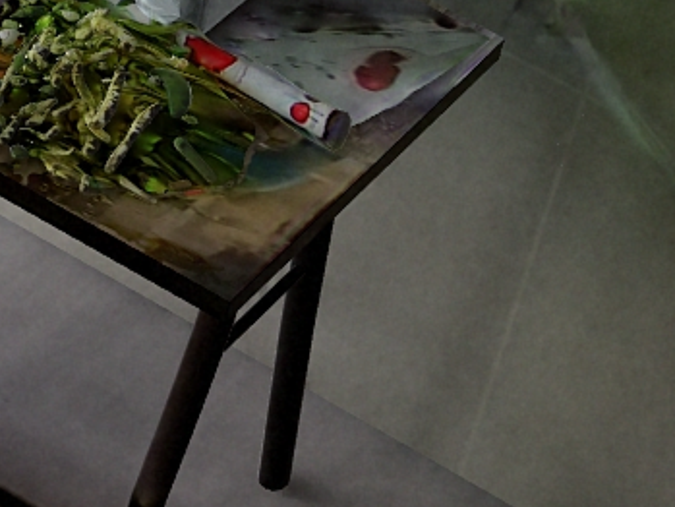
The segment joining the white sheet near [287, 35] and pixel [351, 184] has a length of 0.25 m.
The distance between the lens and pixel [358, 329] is 4.14 m.
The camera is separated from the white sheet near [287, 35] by 3.58 m.
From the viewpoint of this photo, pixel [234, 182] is 3.37 m away.
